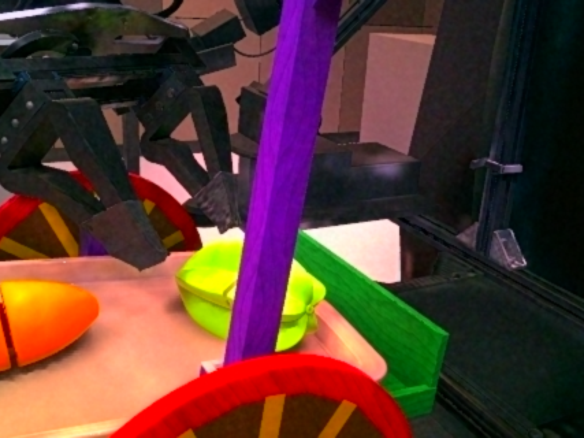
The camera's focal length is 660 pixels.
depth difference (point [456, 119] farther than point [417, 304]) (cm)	18
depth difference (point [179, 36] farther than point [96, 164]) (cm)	11
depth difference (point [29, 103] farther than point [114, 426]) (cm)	5
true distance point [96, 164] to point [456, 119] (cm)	54
